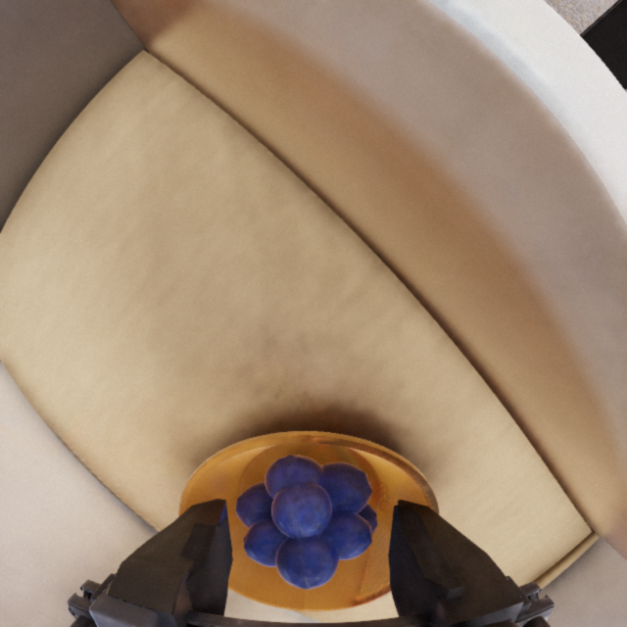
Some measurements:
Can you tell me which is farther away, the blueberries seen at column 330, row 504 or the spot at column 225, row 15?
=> blueberries seen at column 330, row 504
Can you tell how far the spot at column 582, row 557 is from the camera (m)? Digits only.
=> 0.09
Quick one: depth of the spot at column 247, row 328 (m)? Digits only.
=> 0.10
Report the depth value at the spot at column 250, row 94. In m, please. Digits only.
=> 0.06
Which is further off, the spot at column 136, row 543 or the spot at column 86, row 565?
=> spot at column 136, row 543
